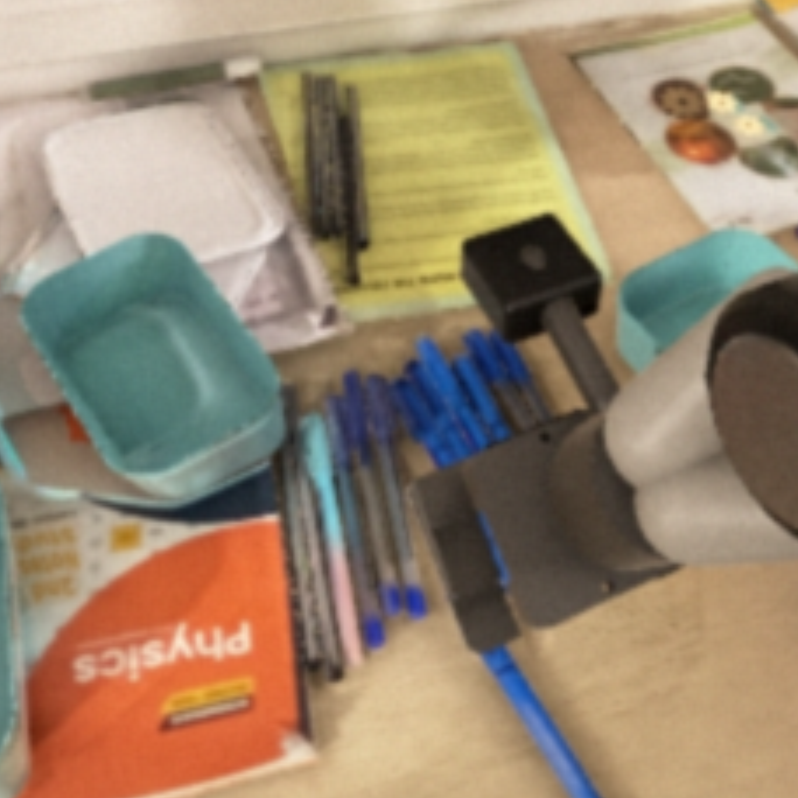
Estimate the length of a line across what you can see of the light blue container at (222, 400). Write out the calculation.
Real size ≈ 9.4 cm
Edges: (77, 414), (237, 317)
Size in the image = sqrt((237 - 77)^2 + (414 - 317)^2) = 187 px
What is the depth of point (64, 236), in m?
0.672
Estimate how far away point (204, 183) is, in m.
0.709
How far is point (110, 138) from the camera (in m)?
0.741
